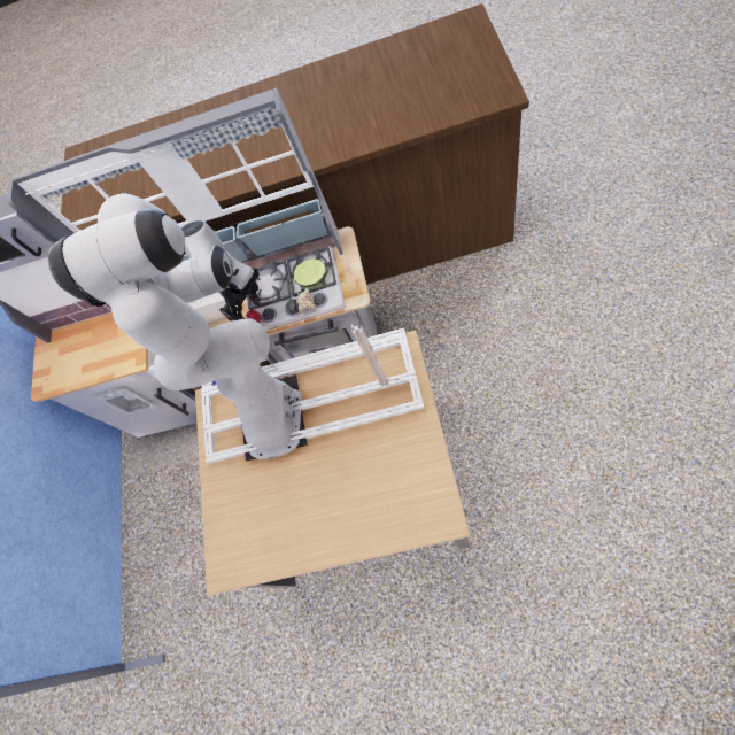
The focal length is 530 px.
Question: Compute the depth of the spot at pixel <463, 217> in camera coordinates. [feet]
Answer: Looks like 6.3 feet.

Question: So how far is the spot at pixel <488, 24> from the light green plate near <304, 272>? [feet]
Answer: My estimate is 3.2 feet.

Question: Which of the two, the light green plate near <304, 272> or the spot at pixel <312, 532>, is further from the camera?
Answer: I think the light green plate near <304, 272>.

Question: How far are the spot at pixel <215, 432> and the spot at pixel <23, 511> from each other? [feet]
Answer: Somewhere around 2.1 feet.

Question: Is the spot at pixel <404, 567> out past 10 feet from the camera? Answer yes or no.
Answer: no

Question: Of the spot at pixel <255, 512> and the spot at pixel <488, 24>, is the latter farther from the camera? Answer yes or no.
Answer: yes

